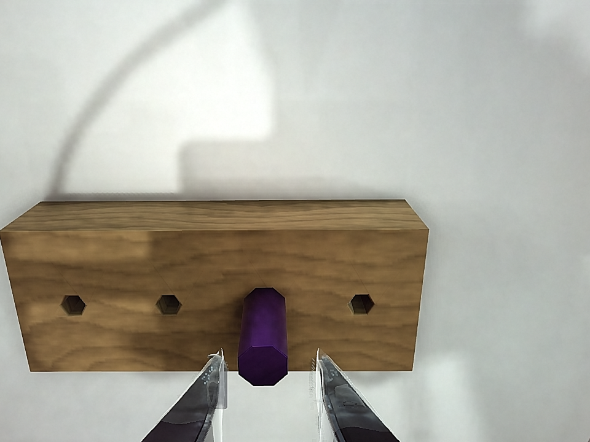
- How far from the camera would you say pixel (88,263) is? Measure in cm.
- 12.3 cm
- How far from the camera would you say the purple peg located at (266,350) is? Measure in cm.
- 10.4 cm
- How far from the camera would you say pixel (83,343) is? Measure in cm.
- 13.2 cm
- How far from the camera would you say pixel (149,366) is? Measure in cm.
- 13.6 cm
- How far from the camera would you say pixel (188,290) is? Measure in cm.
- 12.7 cm
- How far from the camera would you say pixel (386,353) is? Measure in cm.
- 13.7 cm
